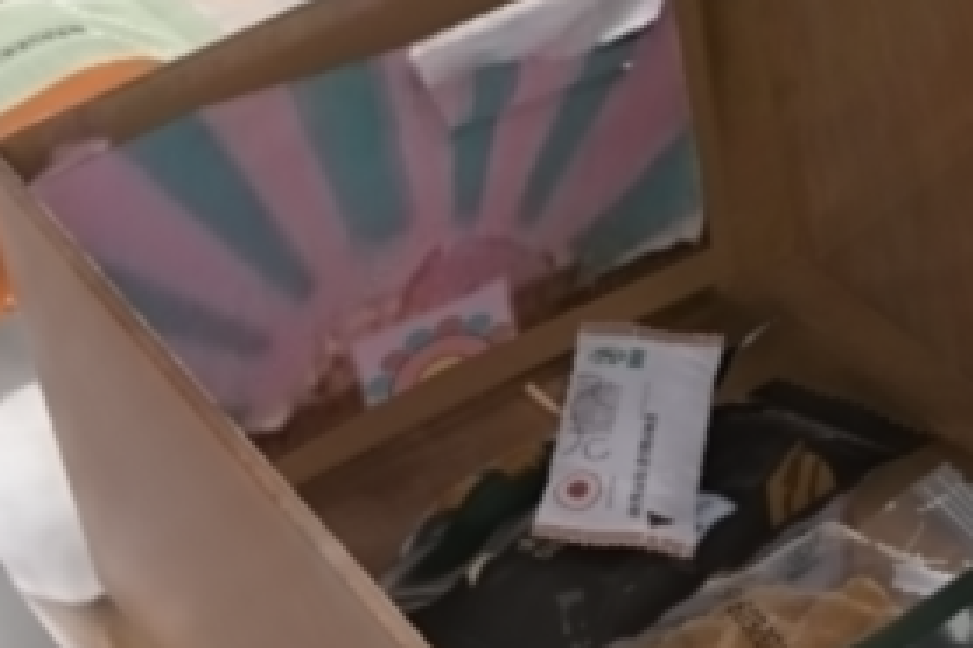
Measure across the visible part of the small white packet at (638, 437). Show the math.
Actual span: about 2.5 cm
Endpoints: (560, 427), (703, 446)
Apparent span = sqrt((703 - 560)^2 + (446 - 427)^2) = 144 px
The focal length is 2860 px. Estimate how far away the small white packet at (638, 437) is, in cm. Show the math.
Depth = focal length * actual span / apparent span = 2860 * 2.5 / 144 = 49.7 cm
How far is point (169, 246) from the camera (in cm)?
53.9
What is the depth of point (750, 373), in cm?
58.3
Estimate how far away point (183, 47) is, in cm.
69.9
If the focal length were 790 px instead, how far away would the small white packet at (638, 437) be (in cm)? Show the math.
Depth = focal length * actual span / apparent span = 790 * 2.5 / 144 = 13.7 cm
